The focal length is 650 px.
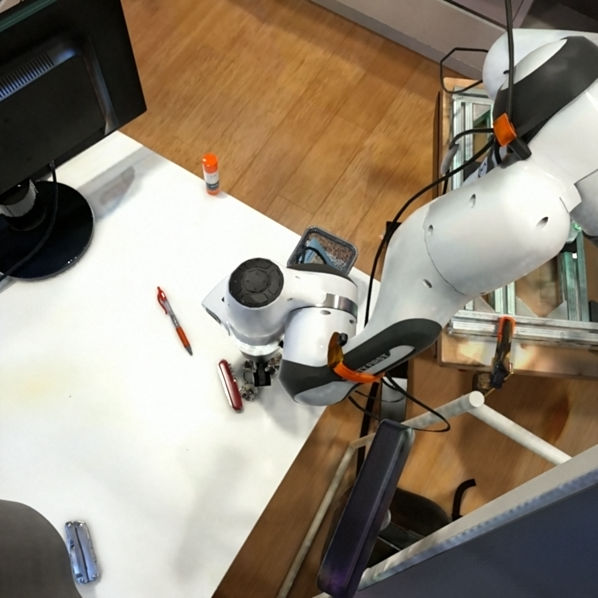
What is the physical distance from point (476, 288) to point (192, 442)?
2.056 feet

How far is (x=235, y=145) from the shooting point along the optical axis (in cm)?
216.8

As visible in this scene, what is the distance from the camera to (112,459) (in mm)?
1076

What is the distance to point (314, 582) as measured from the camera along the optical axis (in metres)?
1.704

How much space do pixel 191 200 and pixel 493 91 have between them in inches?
23.88

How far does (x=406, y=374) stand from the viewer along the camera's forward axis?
5.778 ft

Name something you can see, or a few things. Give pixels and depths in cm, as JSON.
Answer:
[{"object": "black cable", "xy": [52, 219], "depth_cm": 117.4}, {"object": "mesh basket", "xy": [318, 228], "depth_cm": 111.1}, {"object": "pen", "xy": [188, 348], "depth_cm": 114.1}, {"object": "multitool", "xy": [87, 571], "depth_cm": 99.9}]

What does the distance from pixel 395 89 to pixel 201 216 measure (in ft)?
4.275

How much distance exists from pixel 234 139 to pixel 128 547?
4.833 feet

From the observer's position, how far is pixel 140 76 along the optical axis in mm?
2244

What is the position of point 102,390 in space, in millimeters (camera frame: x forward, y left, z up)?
(1116, 335, -156)

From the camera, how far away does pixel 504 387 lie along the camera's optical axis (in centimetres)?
192.6

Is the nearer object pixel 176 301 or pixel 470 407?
pixel 470 407

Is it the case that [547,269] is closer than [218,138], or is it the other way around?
[547,269]

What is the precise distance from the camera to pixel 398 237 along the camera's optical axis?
684mm

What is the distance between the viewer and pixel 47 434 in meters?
1.084

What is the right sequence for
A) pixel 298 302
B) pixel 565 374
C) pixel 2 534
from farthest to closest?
pixel 565 374
pixel 298 302
pixel 2 534

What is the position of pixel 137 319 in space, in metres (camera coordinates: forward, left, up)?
(1.165, 0.288, -0.037)
